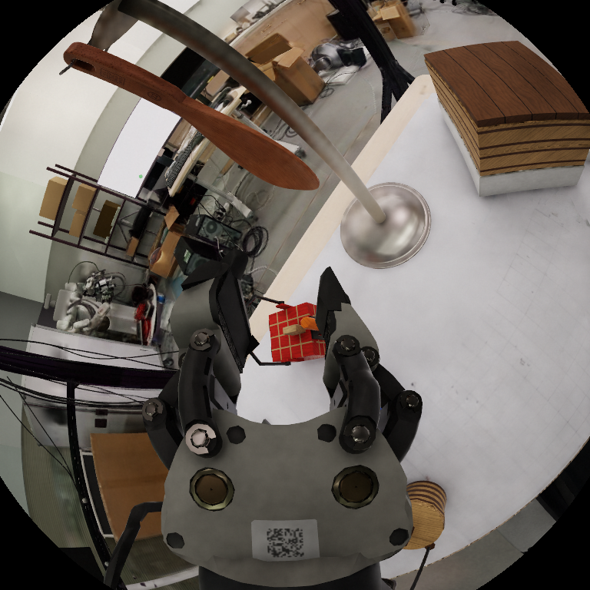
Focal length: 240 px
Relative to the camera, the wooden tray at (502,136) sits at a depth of 13.8 centimeters.
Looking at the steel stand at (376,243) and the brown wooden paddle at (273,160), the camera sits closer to the brown wooden paddle.
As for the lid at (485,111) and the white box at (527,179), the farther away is the white box.
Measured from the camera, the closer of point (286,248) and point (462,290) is point (462,290).
